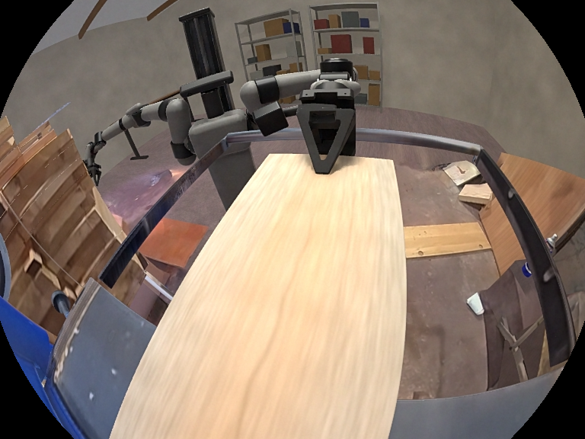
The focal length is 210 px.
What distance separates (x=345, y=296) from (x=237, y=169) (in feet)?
2.305

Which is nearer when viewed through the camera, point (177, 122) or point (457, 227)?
point (177, 122)

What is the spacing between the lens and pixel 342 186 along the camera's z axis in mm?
198

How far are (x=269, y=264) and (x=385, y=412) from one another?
0.119m

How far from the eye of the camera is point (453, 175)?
1401mm

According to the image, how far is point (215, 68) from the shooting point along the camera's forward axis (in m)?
0.575

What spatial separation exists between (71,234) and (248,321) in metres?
0.566

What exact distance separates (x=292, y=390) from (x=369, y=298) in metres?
0.069

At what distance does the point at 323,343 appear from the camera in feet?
0.335

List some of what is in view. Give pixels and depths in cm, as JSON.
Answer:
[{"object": "light wooden board", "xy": [423, 236], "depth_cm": 113.5}, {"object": "small light wood offcut", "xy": [472, 197], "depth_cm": 111.9}]

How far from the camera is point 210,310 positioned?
4.88 inches

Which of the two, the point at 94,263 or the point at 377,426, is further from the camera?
the point at 94,263

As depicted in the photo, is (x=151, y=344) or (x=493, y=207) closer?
(x=151, y=344)

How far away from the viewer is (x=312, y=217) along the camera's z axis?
17.3 centimetres

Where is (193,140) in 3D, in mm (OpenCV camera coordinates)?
(-322, -255, 607)

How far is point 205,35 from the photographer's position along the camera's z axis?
1.606 feet

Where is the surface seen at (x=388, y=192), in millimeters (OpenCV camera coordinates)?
(89, -25, 184)

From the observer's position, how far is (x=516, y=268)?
1.862ft
